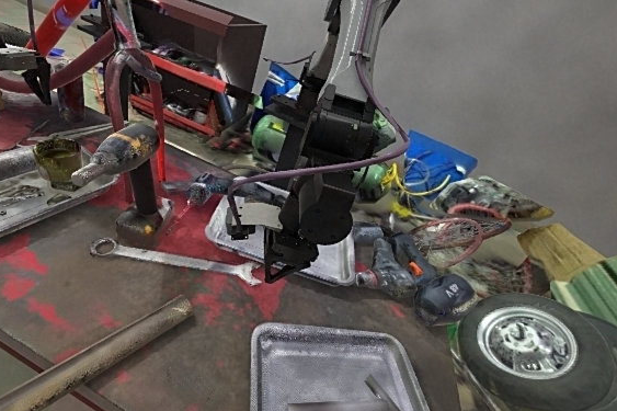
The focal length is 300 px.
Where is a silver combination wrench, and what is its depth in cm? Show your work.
Pixel: (248, 264)
Opposite edges: (89, 243), (250, 272)
Size in the image = sqrt((250 - 89)^2 + (272 - 243)^2) = 164 px
Physical size: about 30.8 cm
Depth = focal length * physical size / size in the image = 300 * 30.8 / 164 = 56.3 cm
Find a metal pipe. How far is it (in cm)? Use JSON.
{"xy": [49, 386], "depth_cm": 36.0}
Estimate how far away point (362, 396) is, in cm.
47.5
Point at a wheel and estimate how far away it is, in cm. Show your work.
Pixel: (525, 358)
Opposite edges: (529, 408), (542, 296)
Size in the image = sqrt((542 - 529)^2 + (408 - 296)^2) = 113 px
Physical size: about 37.0 cm
Depth = focal length * physical size / size in the image = 300 * 37.0 / 113 = 98.2 cm
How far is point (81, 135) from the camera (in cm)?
82.0
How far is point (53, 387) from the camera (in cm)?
36.1
